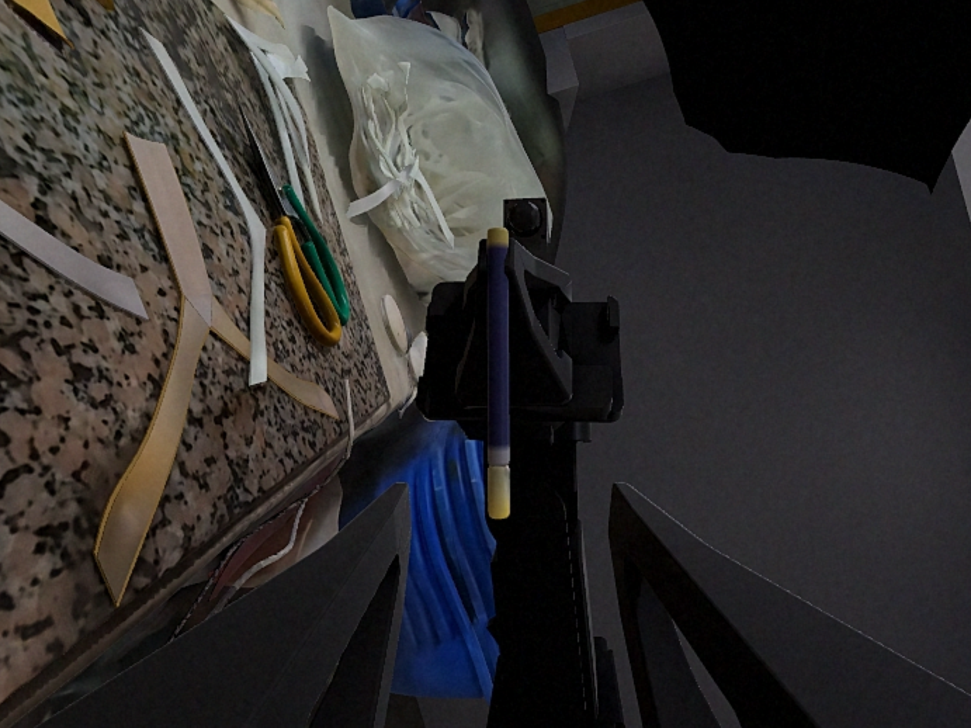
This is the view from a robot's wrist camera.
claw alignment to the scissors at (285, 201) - Left by 16.4 centimeters / up by 0.4 centimeters
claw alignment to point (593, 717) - Right by 5.6 centimeters / down by 26.8 centimeters
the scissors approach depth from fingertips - 33.6 centimeters
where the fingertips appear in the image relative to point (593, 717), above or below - Above
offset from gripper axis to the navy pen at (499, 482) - Left by 0.2 centimeters / down by 4.7 centimeters
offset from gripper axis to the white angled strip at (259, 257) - Left by 16.0 centimeters / down by 2.0 centimeters
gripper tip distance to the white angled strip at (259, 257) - 31.0 centimeters
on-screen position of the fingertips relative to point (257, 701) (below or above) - Above
